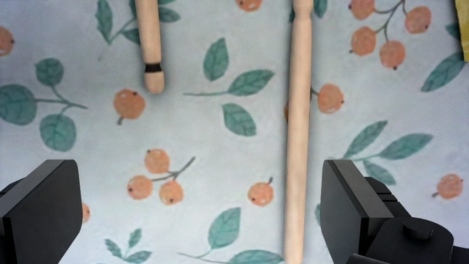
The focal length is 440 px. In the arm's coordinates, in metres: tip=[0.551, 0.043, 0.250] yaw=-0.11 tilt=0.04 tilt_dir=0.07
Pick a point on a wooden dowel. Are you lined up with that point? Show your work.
Wooden dowel: at (291, 249)
Spot straight below the gripper: (210, 70)
Error right in the picture ≈ 0.069 m
Error up in the picture ≈ -0.152 m
Picture right, in the arm's axes = (cos(yaw), sin(yaw)) = (cos(-0.11), sin(-0.11)) = (0.994, -0.110)
Picture up, in the arm's axes = (-sin(yaw), cos(yaw)) = (0.110, 0.994)
Move = error right · picture right + error up · picture up = 0.069 · (0.994, -0.110) + (-0.152) · (0.110, 0.994) = (0.052, -0.159) m
Goal = tip + move = (0.551, 0.043) + (0.052, -0.159) = (0.603, -0.116) m
Length of the move = √(0.052² + (-0.159)²) = 0.167 m
Lined up (within 0.02 m)? 0.167 ≥ 0.02, so no
